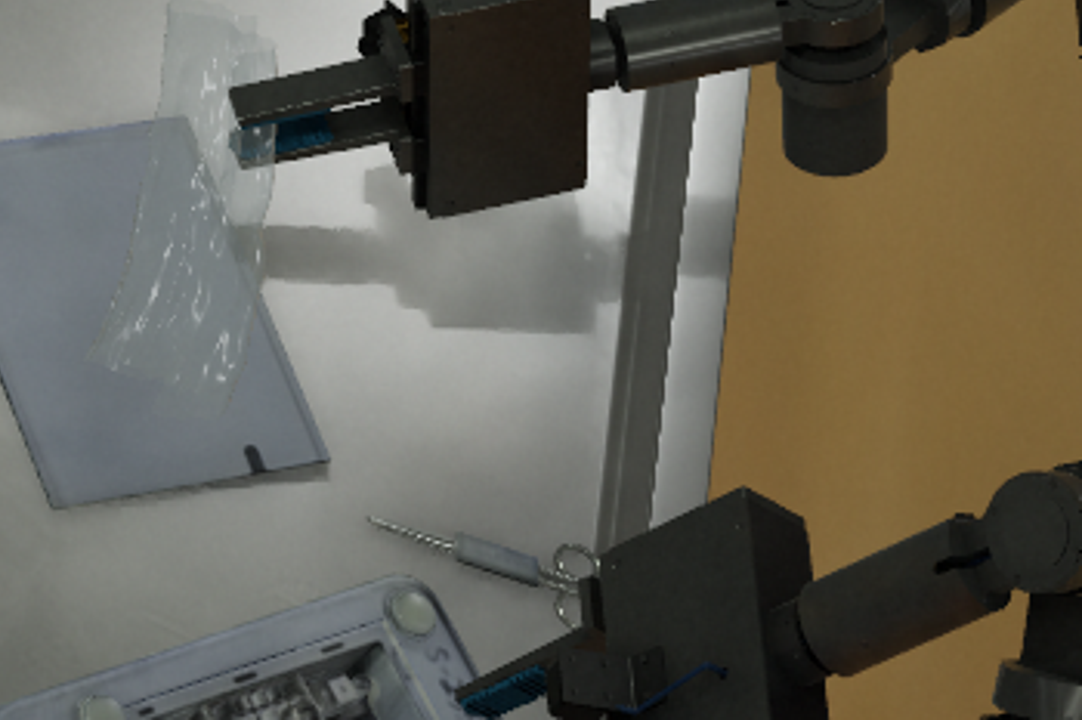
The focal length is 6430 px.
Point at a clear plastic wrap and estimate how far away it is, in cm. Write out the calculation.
Location: (205, 298)
Opposite edges: (136, 197), (262, 227)
Apparent size = sqrt((262 - 136)^2 + (227 - 197)^2) = 130 px
True size ≈ 6.6 cm
Distance = focal length * true size / apparent size = 6430 * 6.6 / 130 = 326.4 cm
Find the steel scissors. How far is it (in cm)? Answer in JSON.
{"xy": [505, 557], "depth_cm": 327.2}
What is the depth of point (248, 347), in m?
3.251
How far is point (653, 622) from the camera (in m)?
2.783
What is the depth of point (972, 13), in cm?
329.4
